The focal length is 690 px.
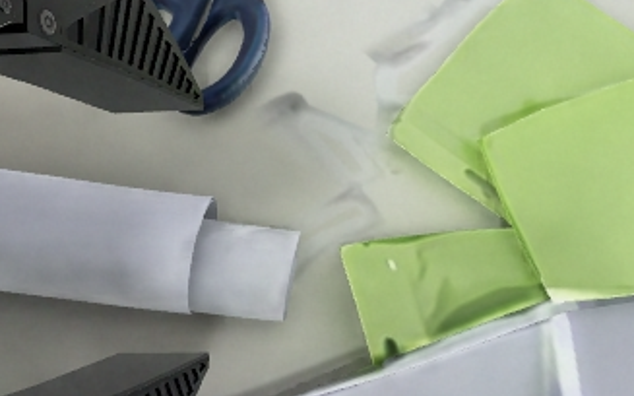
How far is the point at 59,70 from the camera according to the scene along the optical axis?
0.160 meters

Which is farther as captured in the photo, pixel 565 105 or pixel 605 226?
pixel 565 105

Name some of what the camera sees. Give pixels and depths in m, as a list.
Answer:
- short white paper roll (45, 214): 0.277 m

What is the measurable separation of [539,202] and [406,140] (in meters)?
0.074

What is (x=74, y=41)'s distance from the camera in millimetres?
150

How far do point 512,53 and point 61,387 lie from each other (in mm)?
290

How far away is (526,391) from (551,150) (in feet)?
0.391

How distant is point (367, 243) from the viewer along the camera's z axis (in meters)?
0.305

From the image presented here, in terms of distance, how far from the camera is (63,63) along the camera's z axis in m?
0.153

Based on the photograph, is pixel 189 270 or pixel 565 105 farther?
pixel 565 105

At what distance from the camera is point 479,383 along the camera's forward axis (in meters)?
0.282

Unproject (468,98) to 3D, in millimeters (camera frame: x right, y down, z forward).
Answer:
(80, -53, 359)

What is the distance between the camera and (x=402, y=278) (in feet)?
0.991

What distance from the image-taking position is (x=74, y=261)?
27.5cm

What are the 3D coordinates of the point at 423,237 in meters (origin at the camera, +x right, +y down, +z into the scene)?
(0.049, 0.018, 0.313)

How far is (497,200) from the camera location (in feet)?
1.091

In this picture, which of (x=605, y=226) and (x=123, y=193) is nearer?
(x=123, y=193)

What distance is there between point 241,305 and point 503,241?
12.4 cm
